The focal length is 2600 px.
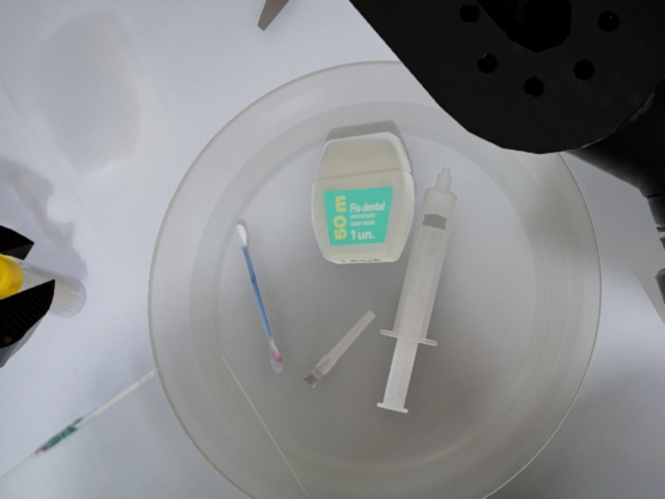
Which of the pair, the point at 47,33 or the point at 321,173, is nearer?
the point at 321,173

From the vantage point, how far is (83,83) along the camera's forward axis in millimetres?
1391

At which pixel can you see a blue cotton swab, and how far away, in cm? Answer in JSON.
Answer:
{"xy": [242, 242], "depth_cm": 133.6}

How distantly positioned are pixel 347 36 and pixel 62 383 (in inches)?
9.28

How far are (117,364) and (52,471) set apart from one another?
6.6 cm

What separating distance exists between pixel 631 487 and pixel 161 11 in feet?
1.171

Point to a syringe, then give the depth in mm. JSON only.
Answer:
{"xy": [435, 218], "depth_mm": 1294}

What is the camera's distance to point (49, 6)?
4.604ft

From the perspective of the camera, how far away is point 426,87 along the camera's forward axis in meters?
0.740

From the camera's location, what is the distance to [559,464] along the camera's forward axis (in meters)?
1.282

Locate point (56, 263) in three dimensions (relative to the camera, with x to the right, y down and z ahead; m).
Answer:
(-0.146, 0.007, 1.381)

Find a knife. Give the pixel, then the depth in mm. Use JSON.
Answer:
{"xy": [269, 12], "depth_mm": 1359}

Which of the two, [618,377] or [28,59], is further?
[28,59]

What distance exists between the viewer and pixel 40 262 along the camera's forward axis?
54.49 inches

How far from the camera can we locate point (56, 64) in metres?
1.397

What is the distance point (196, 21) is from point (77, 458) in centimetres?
23.9

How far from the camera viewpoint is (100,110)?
138.5cm

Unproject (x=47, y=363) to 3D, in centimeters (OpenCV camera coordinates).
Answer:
(-15.1, 6.0, 137.5)

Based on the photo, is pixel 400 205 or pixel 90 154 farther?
pixel 90 154

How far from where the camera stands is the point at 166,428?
134.8 cm
